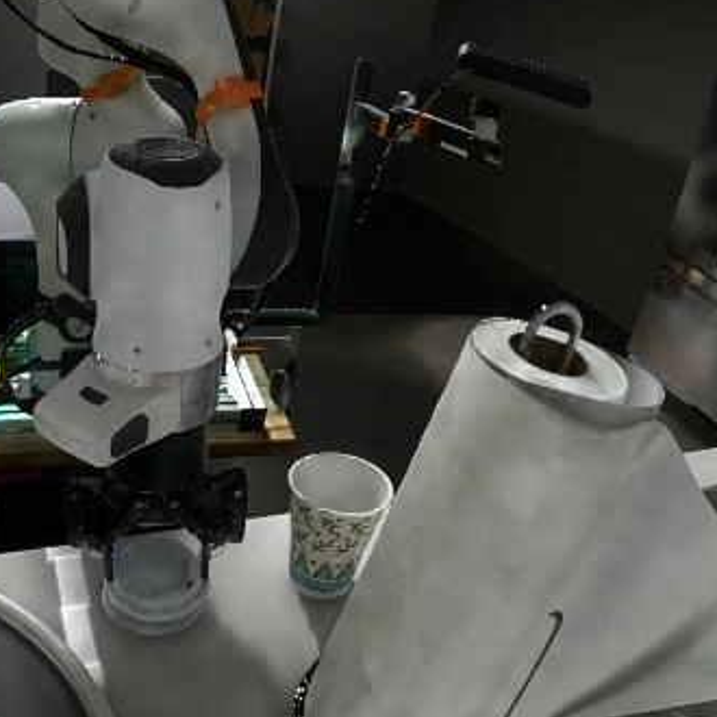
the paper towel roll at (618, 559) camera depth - 13.3 in
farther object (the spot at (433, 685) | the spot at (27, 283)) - The spot at (27, 283)
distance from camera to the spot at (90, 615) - 20.0 in
